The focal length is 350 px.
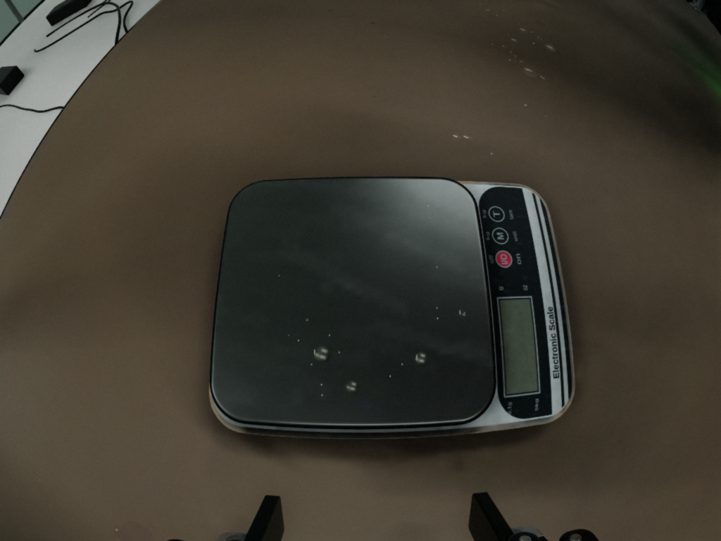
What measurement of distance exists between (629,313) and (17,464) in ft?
1.662

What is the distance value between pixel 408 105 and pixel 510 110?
88 mm

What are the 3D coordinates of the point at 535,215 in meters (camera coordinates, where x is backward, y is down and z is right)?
(-0.199, -0.035, 0.110)

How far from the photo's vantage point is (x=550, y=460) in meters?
0.169

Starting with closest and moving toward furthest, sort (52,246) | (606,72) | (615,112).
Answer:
(52,246) < (615,112) < (606,72)

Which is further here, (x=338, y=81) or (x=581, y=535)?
(x=338, y=81)

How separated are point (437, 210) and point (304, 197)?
74 mm

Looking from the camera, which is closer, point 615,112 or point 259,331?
point 259,331

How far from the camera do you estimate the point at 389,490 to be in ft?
0.553

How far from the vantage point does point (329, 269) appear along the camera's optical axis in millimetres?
176

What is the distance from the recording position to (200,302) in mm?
206

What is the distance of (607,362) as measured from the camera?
0.187m

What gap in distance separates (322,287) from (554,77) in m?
0.306

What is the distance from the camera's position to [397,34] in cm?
28.9

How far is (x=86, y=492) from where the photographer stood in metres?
0.160

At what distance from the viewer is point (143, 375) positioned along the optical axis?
0.624ft

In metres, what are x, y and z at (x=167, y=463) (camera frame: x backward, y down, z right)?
(-0.172, 0.121, -0.120)
